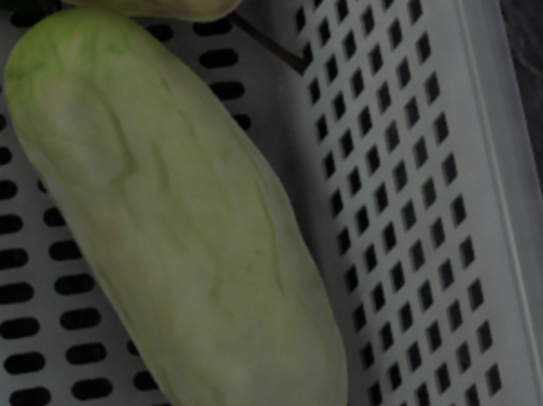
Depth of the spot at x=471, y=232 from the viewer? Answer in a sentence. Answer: I'd estimate 73.0 cm.
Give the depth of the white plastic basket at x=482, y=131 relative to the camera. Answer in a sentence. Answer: The depth is 72.8 cm.
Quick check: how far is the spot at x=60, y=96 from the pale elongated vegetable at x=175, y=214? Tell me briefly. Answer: Just about 4.3 cm.
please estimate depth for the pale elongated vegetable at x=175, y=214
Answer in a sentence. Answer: Its depth is about 78.2 cm.
